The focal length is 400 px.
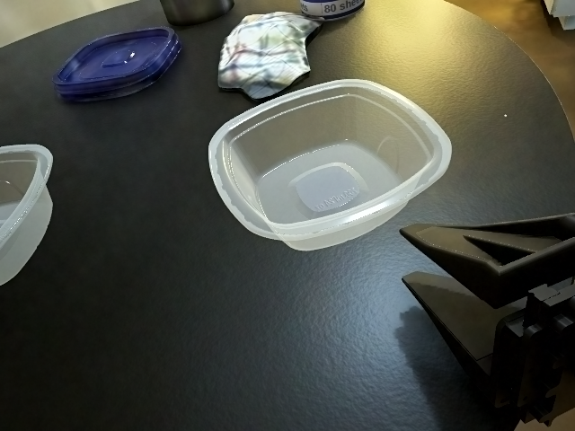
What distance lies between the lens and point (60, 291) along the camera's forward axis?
0.339 meters

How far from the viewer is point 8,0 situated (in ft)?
3.986

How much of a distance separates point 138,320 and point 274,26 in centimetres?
44.3

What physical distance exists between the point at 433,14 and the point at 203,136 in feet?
1.259

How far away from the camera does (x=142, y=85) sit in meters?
0.578

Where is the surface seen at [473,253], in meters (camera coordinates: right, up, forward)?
(0.095, -0.020, 0.205)

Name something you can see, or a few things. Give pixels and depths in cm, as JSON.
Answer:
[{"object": "blue lunchbox lid", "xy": [141, 83], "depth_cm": 57.7}, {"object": "white checked cloth", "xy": [252, 52], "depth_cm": 54.8}, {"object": "clear lunchbox", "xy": [291, 171], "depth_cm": 39.0}]

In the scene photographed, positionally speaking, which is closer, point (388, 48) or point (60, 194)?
point (60, 194)

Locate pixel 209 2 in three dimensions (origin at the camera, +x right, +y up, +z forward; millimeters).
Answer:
(-137, 375, 701)

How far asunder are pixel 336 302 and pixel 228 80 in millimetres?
360

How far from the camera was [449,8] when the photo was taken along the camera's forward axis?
58.1 centimetres

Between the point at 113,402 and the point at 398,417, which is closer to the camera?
the point at 398,417

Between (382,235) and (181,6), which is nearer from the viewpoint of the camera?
(382,235)

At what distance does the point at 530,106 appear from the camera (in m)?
0.395

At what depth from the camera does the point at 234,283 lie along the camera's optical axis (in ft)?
1.023

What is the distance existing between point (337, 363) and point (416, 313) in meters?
0.063

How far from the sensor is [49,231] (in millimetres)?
396

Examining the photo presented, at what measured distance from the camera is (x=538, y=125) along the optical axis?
374 mm
